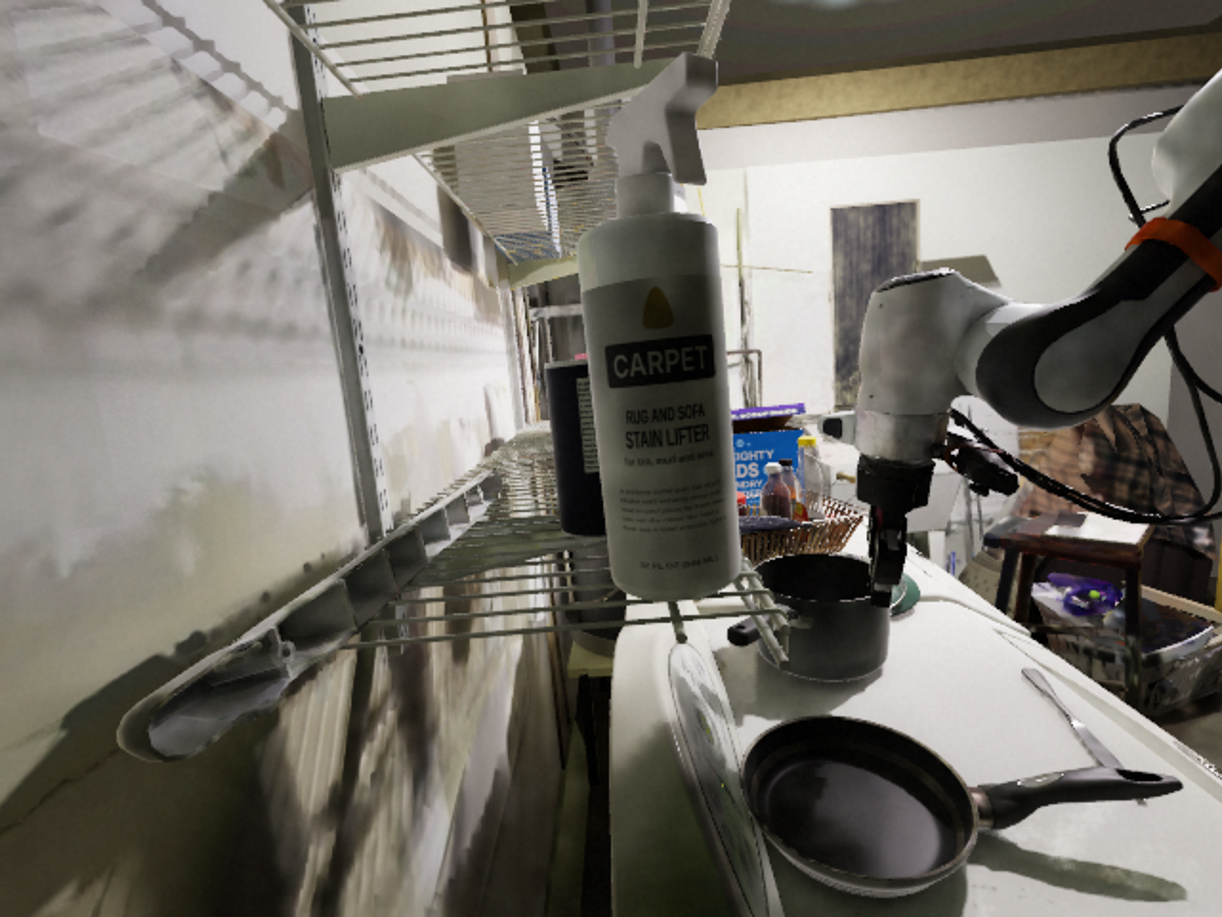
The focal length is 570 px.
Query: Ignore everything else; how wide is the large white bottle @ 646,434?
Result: 0.075 meters
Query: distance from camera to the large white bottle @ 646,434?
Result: 0.300 meters
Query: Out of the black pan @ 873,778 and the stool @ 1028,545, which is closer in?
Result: the black pan
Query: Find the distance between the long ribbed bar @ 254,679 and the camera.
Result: 0.262 meters
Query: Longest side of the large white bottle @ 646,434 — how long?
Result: 0.201 meters
